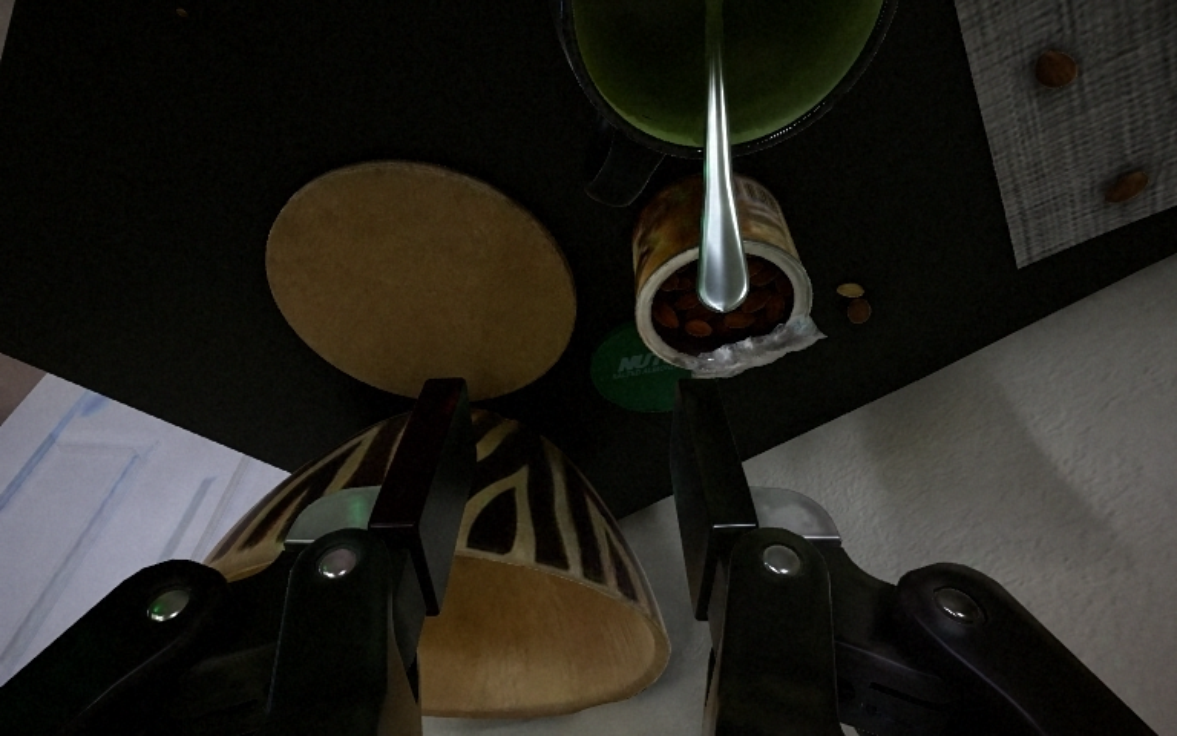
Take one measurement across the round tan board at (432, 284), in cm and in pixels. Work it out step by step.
Real size ≈ 18.0 cm
Opposite edges: (269, 230), (573, 331)
Size in pixels = √((573 − 269)² + (331 − 230)²) = 320 px
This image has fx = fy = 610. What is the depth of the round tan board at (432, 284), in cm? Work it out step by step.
Depth = focal length × real size ÷ size in pixels = 610 × 18.0 ÷ 320 = 34.3 cm
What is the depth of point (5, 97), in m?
0.29
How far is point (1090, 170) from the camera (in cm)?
30.7
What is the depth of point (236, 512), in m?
1.05
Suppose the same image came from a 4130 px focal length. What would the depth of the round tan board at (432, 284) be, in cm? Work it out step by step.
Depth = focal length × real size ÷ size in pixels = 4130 × 18.0 ÷ 320 = 232.3 cm
